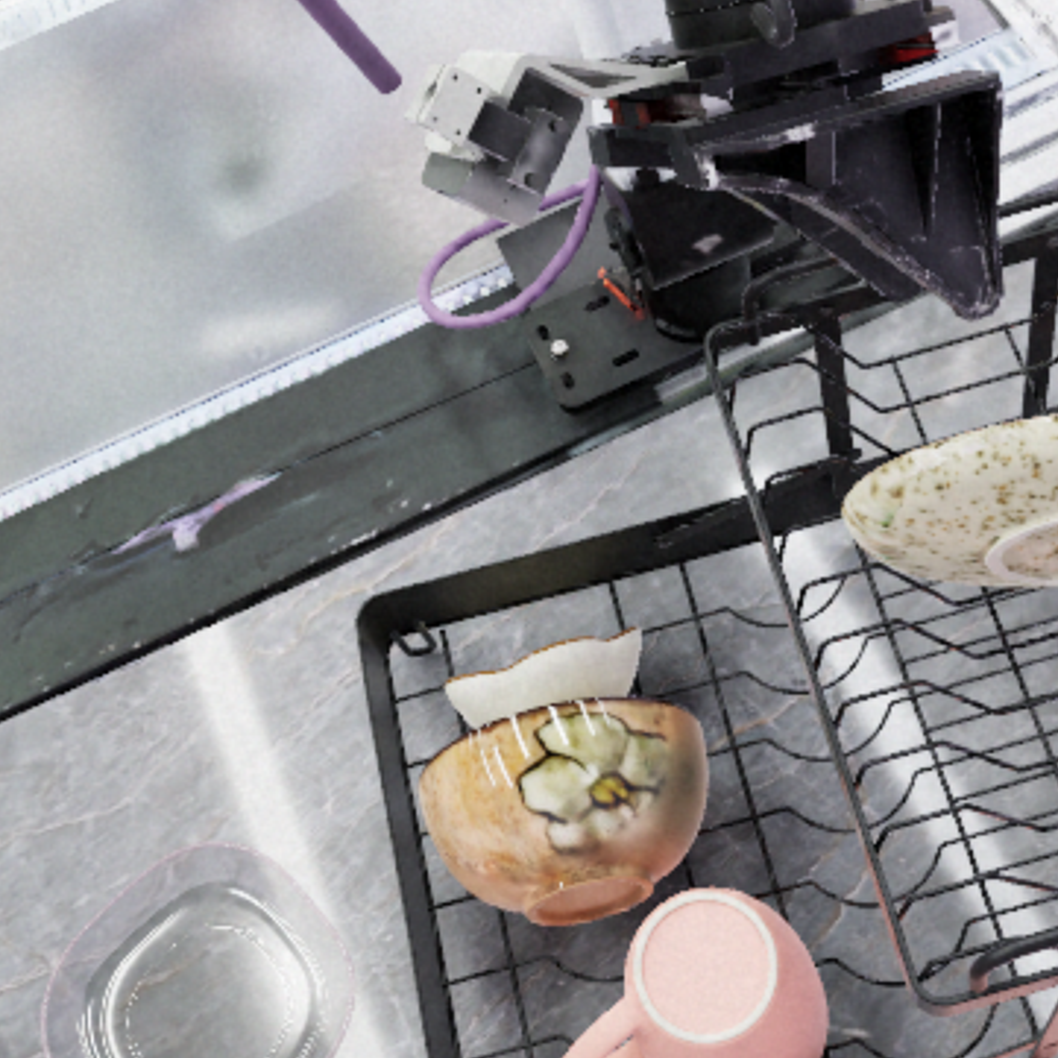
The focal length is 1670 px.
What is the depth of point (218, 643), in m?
0.906
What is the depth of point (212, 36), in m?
1.135
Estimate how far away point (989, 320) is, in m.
0.932
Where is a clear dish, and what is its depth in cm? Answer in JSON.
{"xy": [145, 1044], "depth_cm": 79.7}
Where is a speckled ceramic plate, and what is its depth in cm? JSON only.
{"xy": [936, 511], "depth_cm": 56.6}
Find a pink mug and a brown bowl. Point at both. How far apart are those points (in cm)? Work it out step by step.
Pink mug: at (757, 980), depth ≈ 65.1 cm
Brown bowl: at (543, 813), depth ≈ 69.4 cm
Offset in the image plane ≈ 10.0 cm
Depth offset = 69.4 - 65.1 = 4.3 cm
Distance = √(offset in the image plane² + depth offset²) = √(10.0² + 4.3²) = 10.9 cm
